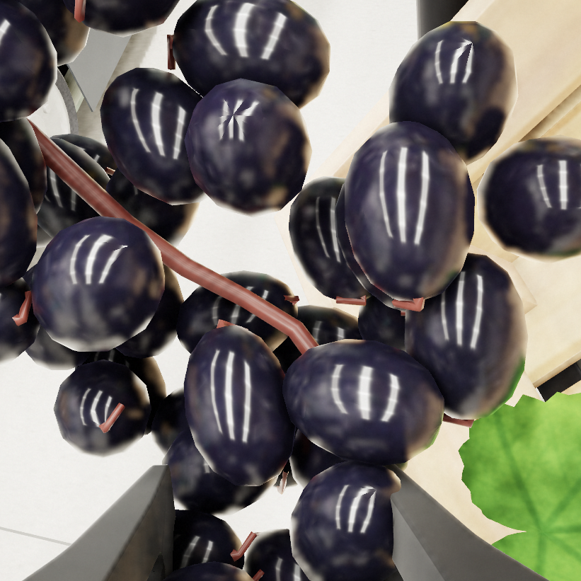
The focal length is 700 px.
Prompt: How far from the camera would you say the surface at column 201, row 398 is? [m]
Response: About 0.106 m

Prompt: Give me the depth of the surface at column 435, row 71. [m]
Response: About 0.098 m

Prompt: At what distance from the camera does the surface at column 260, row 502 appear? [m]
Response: About 0.696 m

